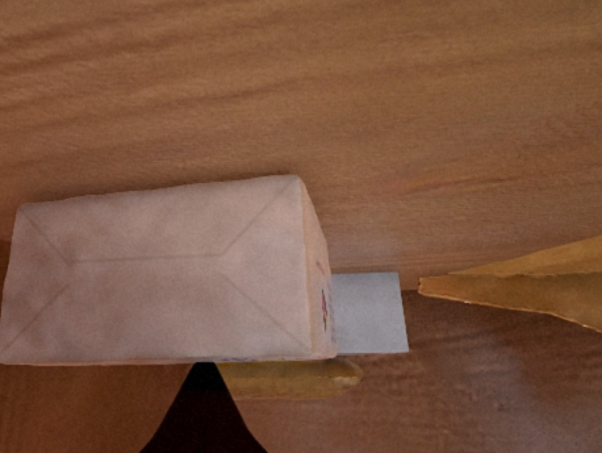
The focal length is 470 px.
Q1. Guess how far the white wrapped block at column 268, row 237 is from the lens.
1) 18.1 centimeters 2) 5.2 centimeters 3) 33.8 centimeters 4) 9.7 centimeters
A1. 4

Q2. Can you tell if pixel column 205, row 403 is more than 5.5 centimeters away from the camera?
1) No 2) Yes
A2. 2

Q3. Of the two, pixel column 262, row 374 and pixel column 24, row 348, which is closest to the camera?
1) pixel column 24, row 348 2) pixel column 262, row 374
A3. 1

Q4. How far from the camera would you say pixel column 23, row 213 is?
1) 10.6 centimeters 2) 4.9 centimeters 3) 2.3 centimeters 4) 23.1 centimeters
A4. 1

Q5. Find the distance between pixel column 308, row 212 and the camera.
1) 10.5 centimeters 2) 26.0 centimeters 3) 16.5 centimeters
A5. 1

